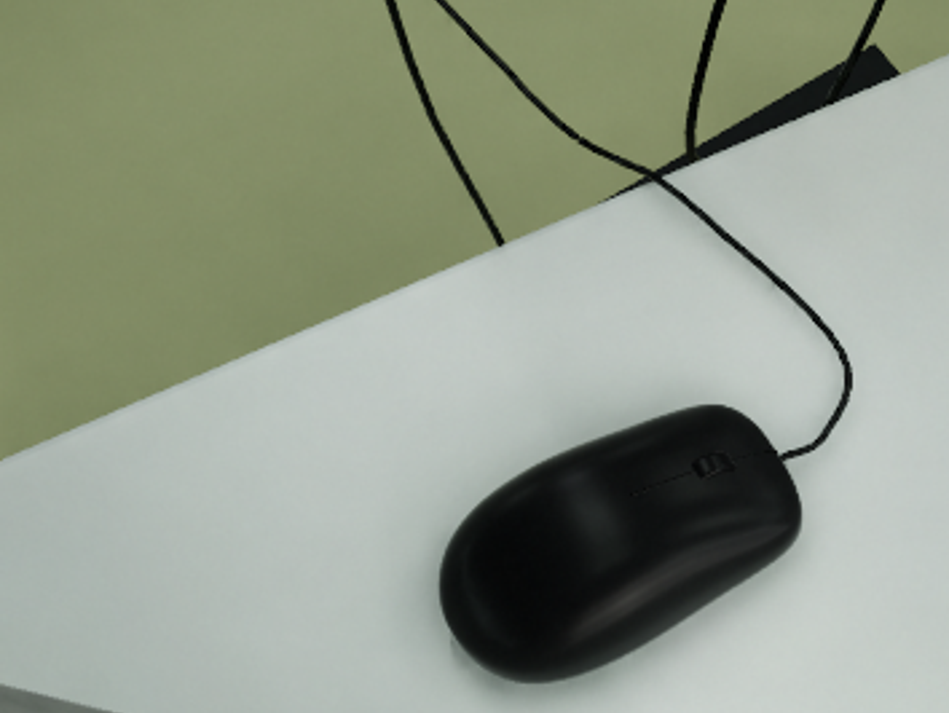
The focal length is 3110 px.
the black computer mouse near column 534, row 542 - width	62 mm.
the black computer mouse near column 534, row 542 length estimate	112 mm.
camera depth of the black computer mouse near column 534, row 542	911 mm.
